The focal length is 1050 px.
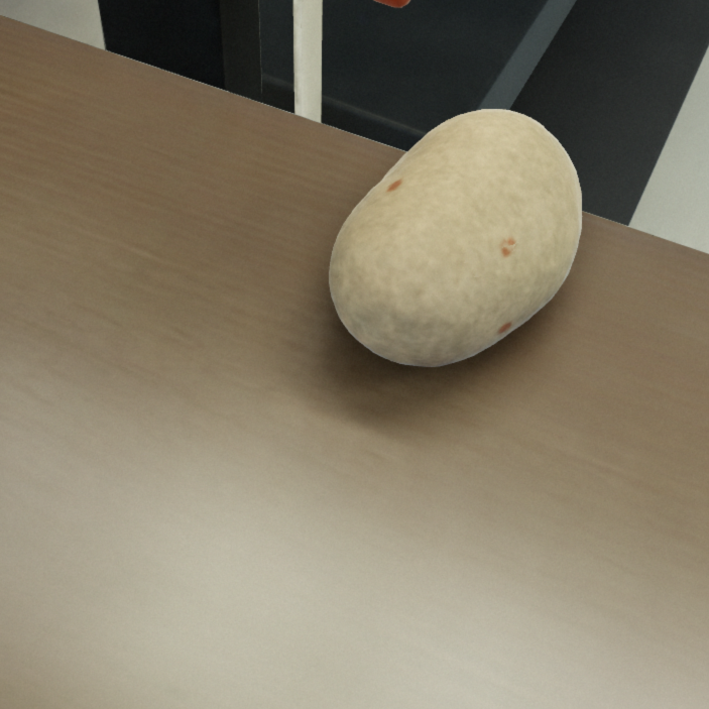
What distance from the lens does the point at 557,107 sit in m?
1.098

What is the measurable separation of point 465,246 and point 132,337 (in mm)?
69

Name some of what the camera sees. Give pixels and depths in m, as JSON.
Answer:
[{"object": "beige potato", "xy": [481, 172], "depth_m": 0.184}]

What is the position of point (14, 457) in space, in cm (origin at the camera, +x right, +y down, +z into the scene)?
(-6.0, 1.8, 18.7)

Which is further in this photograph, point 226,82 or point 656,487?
point 226,82

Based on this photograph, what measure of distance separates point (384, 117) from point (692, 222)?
49.2 centimetres

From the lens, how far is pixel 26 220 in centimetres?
22.1

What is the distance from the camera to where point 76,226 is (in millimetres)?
221

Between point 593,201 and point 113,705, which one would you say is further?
point 593,201

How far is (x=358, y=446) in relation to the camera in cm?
19.2

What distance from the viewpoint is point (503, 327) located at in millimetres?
189

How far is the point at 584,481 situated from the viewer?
0.623 ft

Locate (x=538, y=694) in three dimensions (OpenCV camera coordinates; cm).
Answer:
(2.9, 5.3, 16.6)

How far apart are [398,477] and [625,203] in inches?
34.74

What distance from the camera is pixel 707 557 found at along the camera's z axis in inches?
7.17

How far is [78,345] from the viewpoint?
7.97 inches

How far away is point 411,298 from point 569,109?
3.206ft

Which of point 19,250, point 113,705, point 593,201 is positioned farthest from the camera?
point 593,201
